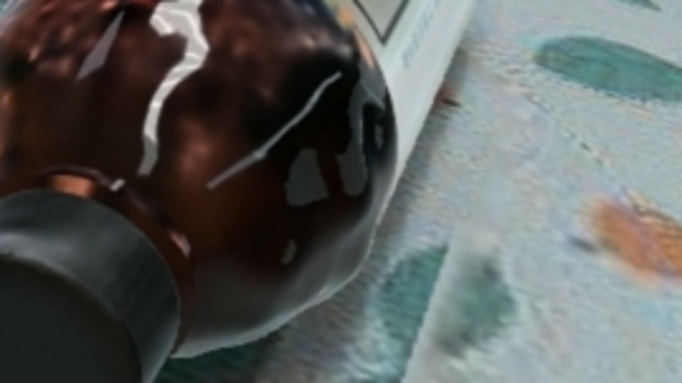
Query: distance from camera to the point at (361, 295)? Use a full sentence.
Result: In camera coordinates, the point at (361, 295) has a depth of 25.9 cm.
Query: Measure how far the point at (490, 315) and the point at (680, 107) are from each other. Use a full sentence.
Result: The segment joining the point at (490, 315) and the point at (680, 107) has a length of 11.3 cm.
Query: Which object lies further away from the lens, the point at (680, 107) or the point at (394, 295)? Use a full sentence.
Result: Comparing the point at (680, 107) with the point at (394, 295), the object at greater depth is the point at (680, 107).
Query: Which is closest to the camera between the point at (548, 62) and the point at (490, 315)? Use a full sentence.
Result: The point at (548, 62) and the point at (490, 315) differ in depth, and the closer of them is the point at (490, 315).
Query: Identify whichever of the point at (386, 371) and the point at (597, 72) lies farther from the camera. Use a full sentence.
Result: Checking the point at (386, 371) against the point at (597, 72), the farther from the camera turns out to be the point at (597, 72).
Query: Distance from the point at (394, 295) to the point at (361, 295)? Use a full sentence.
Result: A string stretched from the point at (361, 295) to the point at (394, 295) would measure 0.6 cm.
